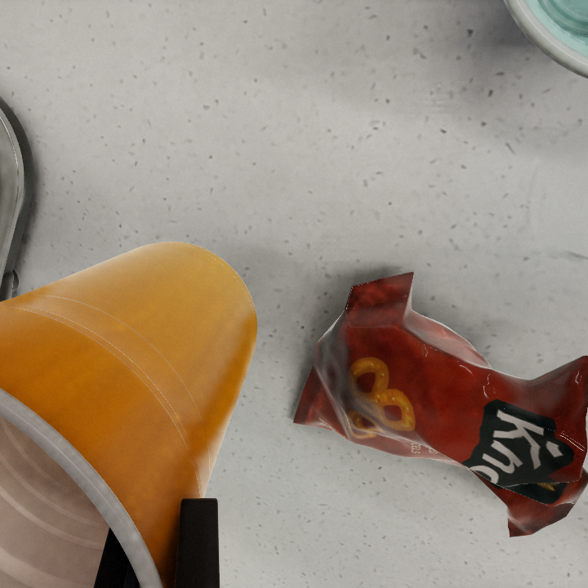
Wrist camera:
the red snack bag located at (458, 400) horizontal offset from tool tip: right 4.3 in
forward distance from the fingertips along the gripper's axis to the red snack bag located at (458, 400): 4.8 in
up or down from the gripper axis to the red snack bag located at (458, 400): down
